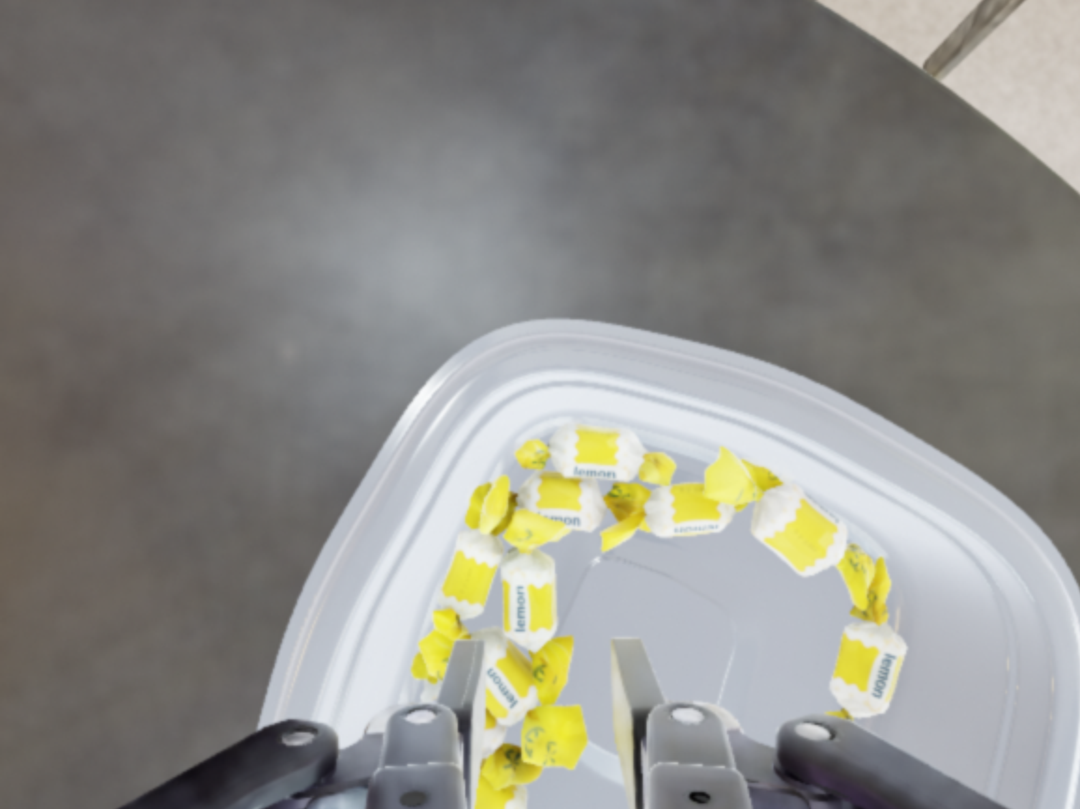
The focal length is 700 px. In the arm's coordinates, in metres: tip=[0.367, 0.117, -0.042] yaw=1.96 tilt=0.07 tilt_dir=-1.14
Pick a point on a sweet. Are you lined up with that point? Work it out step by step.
Sweet: at (533, 621)
Spot straight below the gripper: (560, 607)
Offset right in the image ≈ -0.007 m
Offset up in the image ≈ 0.001 m
Image right, in the arm's axes = (cos(yaw), sin(yaw)) = (cos(1.96), sin(1.96)) = (-0.379, 0.925)
Image up, in the arm's axes = (-sin(yaw), cos(yaw)) = (-0.925, -0.379)
Move = offset right × image right + offset up × image up = -0.007 × (-0.379, 0.925) + 0.001 × (-0.925, -0.379) = (0.002, -0.007) m
Goal = tip + move = (0.367, 0.117) + (0.002, -0.007) = (0.369, 0.110) m
Distance to move = √(0.002² + (-0.007)²) = 0.007 m
Lined up (within 0.02 m)? 0.007 < 0.02, so yes
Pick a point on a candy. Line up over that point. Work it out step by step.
Candy: at (572, 438)
Spot straight below the gripper: (560, 607)
Offset right in the image ≈ 0.004 m
Offset up in the image ≈ 0.051 m
Image right, in the arm's axes = (cos(yaw), sin(yaw)) = (cos(1.96), sin(1.96)) = (-0.379, 0.925)
Image up, in the arm's axes = (-sin(yaw), cos(yaw)) = (-0.925, -0.379)
Move = offset right × image right + offset up × image up = 0.004 × (-0.379, 0.925) + 0.051 × (-0.925, -0.379) = (-0.049, -0.016) m
Goal = tip + move = (0.367, 0.117) + (-0.049, -0.016) = (0.318, 0.101) m
Distance to move = √((-0.049)² + (-0.016)²) = 0.052 m
Lined up before moving (within 0.02 m)? 0.052 ≥ 0.02, so no
